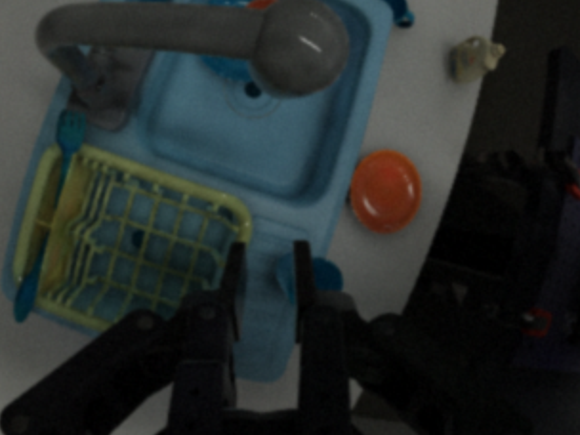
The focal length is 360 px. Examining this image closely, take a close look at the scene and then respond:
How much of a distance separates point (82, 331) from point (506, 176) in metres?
0.52

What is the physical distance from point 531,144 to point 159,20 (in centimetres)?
171.3

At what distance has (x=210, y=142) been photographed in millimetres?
332

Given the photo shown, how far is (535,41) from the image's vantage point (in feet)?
4.43

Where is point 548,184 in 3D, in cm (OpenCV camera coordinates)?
(32.1, -2.9, 37.1)

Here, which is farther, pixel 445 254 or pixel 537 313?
pixel 445 254

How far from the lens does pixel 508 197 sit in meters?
1.33

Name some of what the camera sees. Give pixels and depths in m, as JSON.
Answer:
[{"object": "blue utensil", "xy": [27, 304], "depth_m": 0.232}, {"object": "orange plate", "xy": [378, 176], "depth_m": 0.423}, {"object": "cream toy", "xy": [468, 58], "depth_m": 0.405}, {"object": "yellow-green drying rack", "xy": [63, 243], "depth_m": 0.270}, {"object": "blue toy sink", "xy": [100, 42], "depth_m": 0.107}]

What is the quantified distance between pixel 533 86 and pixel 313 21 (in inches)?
69.88

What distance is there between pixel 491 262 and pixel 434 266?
46.4cm

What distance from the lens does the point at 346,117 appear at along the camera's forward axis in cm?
31.1

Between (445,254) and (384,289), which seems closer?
(384,289)

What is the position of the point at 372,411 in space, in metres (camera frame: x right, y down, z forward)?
(0.313, 0.752, 1.240)

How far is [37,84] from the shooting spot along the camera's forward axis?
12.30 inches

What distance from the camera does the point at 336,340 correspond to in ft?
0.32

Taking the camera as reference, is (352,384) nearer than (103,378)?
No

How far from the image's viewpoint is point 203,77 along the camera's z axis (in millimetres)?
324

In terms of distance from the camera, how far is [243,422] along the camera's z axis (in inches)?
3.05
